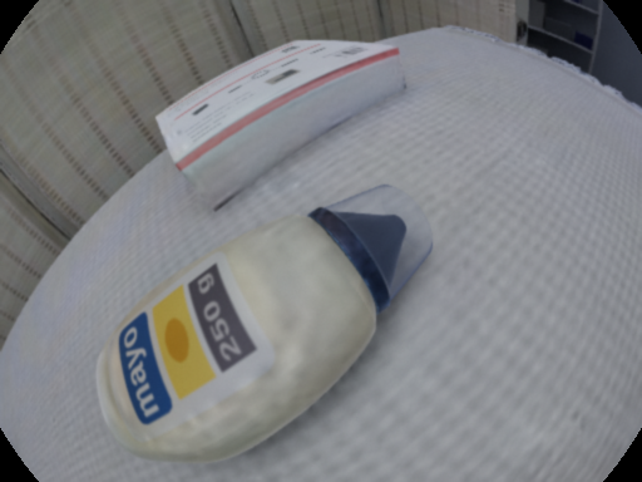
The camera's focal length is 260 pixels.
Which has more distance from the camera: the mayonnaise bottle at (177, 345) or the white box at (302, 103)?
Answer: The white box
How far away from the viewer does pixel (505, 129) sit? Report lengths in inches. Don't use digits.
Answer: Six inches
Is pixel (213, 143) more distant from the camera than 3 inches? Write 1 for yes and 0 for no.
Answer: 1
